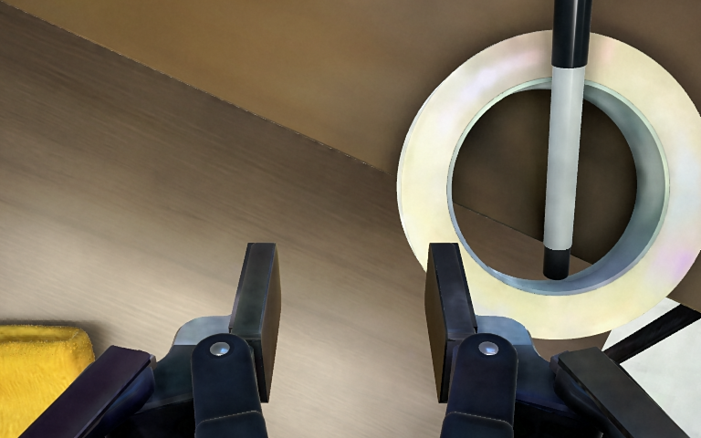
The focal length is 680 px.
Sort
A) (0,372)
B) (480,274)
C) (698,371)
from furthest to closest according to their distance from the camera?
(698,371)
(0,372)
(480,274)

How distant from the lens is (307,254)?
1.323 feet

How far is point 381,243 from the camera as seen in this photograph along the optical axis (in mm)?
402

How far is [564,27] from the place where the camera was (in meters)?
0.221

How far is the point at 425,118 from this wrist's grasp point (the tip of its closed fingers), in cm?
8.2

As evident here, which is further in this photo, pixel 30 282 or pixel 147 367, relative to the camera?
pixel 30 282

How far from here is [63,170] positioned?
0.401 meters

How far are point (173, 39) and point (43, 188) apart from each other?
18.5cm

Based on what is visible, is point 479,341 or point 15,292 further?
point 15,292

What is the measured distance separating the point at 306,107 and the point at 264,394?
0.142 m

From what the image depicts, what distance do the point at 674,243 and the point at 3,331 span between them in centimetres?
36.2

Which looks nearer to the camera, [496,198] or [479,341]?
[479,341]

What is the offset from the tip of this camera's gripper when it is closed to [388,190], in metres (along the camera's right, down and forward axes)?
(0.022, -0.031, 0.217)

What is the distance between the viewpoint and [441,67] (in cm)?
26.5

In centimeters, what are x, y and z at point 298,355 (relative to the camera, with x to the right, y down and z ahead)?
(-3.1, 8.3, 40.9)

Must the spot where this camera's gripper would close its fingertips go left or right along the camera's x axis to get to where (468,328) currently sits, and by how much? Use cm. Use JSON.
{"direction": "right", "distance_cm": 2.5}

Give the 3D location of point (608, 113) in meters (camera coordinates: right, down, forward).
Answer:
(0.100, -0.041, 0.263)

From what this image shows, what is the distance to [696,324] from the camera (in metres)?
1.126

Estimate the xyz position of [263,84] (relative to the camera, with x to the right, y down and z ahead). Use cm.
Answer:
(-3.4, -5.3, 26.7)

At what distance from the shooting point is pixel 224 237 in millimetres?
403

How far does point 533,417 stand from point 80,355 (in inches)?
12.64

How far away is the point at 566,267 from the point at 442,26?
10.6 cm

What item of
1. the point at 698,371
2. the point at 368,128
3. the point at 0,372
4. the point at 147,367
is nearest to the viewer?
the point at 147,367

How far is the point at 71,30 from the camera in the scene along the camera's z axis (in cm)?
26.6

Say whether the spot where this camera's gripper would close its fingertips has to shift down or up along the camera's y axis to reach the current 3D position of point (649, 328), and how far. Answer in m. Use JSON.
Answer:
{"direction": "down", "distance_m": 0.046}

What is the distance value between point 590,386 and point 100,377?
9.2 centimetres

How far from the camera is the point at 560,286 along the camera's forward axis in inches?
10.10
